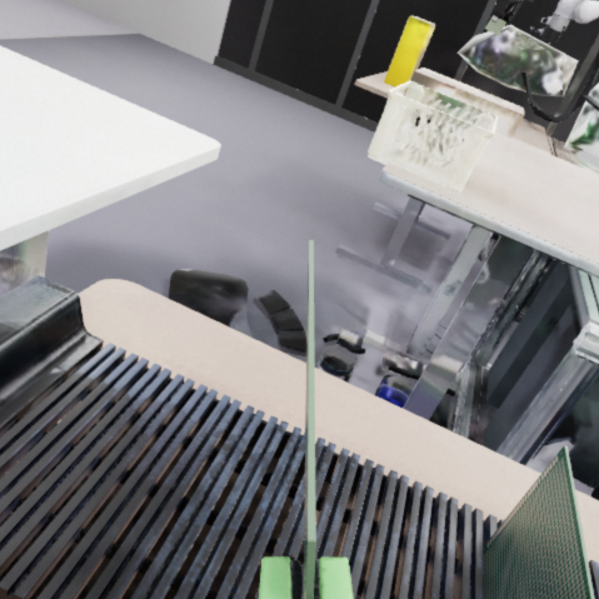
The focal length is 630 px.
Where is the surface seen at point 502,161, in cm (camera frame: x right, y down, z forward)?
(53.7, -34.8, 181.8)

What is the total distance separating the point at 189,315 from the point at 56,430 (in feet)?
0.682

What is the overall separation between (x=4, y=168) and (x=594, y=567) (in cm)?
58.9

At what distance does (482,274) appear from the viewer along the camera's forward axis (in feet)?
4.489

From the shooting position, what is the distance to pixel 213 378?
43.6 centimetres

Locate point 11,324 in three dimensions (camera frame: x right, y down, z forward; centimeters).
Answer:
(-15.3, 1.4, 32.6)

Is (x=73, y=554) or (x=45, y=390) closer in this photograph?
(x=73, y=554)

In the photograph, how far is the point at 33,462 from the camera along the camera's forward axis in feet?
0.919

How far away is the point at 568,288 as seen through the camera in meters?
1.923

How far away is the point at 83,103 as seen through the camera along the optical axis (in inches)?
34.47

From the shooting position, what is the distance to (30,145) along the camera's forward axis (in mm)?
683

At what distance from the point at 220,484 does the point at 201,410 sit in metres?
0.058

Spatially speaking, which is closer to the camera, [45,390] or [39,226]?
[45,390]

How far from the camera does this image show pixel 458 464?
44.5cm

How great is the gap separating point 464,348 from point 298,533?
1191 mm

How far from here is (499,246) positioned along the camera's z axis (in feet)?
4.398
